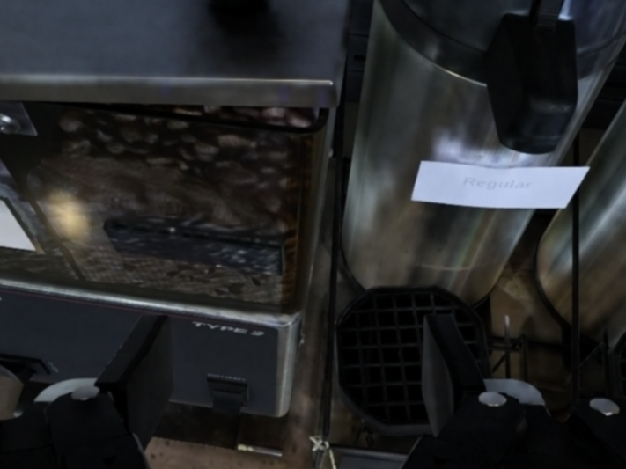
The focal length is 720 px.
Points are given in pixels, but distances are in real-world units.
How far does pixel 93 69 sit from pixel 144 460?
11.8 centimetres

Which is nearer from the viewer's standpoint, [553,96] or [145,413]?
[145,413]

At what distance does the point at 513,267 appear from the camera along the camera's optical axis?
0.659 metres

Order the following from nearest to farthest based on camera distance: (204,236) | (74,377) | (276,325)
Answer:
(204,236) → (276,325) → (74,377)

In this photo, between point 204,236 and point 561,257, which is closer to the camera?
point 204,236

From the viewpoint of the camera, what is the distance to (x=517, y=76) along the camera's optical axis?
0.317 metres

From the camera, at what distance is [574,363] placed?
0.481 metres

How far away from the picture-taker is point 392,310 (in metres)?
0.514

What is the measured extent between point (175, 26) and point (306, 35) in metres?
0.037

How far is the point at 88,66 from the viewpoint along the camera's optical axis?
191 mm

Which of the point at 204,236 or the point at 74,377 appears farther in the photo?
the point at 74,377

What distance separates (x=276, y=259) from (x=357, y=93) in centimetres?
50.9

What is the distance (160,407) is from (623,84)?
0.526 metres

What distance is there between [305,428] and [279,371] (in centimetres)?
20.8

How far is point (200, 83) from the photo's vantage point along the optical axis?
0.606 ft

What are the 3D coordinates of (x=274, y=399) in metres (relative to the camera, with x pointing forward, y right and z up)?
(0.429, -0.023, -0.098)

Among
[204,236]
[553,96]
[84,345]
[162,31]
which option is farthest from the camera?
[84,345]

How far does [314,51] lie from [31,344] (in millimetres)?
287

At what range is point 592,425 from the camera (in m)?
0.122

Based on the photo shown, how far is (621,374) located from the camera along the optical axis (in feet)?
1.666

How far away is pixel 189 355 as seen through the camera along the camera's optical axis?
0.379 metres

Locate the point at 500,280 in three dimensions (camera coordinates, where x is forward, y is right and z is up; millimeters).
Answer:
(652, 171, -42)

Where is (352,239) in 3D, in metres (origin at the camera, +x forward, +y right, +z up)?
(0.588, 0.033, -0.004)
